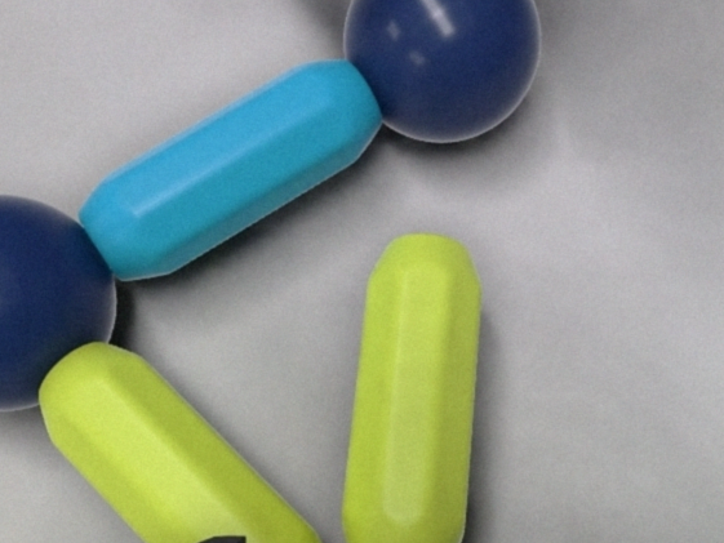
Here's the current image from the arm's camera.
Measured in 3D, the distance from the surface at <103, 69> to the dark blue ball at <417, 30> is 2.8in.
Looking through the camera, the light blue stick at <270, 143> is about 6.3in away.
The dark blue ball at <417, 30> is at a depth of 6.3in.
